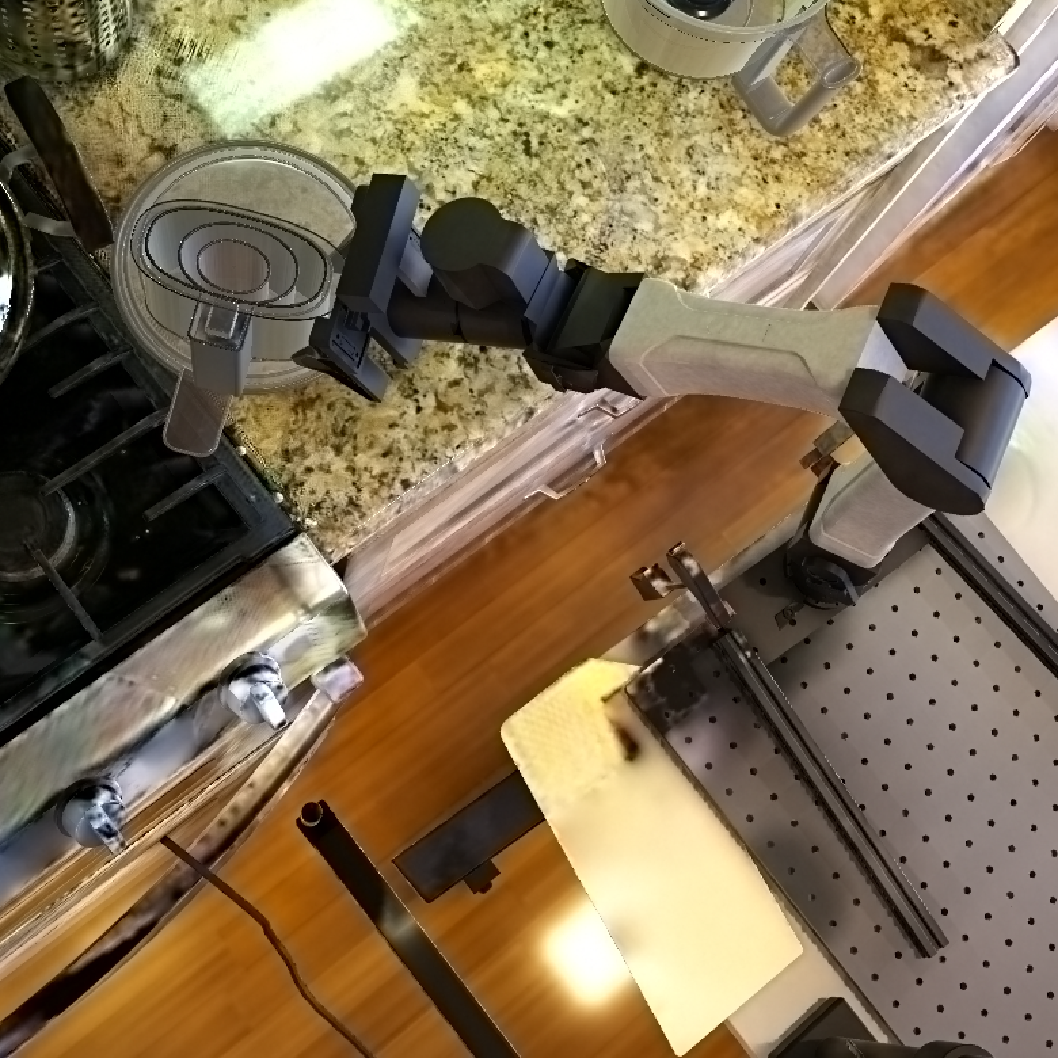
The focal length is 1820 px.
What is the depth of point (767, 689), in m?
1.422
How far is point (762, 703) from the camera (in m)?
1.412
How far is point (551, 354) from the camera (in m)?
1.203
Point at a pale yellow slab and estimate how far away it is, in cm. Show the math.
Pixel: (657, 830)
Endpoints: (559, 678), (741, 1004)
Apparent size = sqrt((741 - 559)**2 + (1004 - 678)**2) = 373 px
Real size ~ 28.2 cm
Distance from the camera = focal length * real size / apparent size = 1820 * 28.2 / 373 = 137.6 cm
